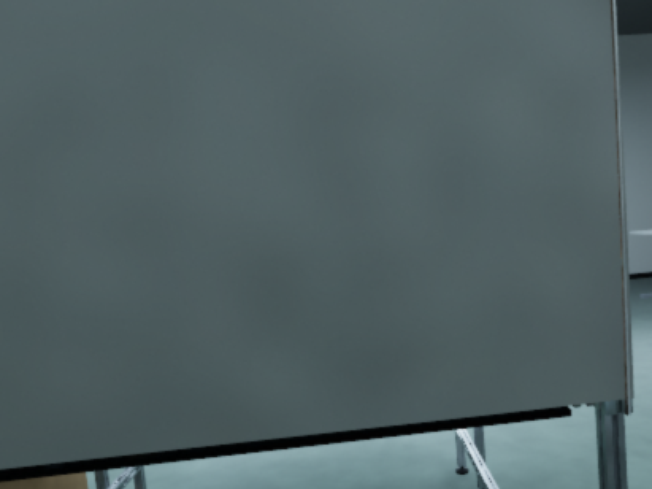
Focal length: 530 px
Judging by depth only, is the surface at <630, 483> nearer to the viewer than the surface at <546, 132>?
no

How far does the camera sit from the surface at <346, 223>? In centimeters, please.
68.4 cm

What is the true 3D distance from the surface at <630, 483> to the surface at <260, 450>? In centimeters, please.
162.1 cm

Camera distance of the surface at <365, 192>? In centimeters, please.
68.1 cm

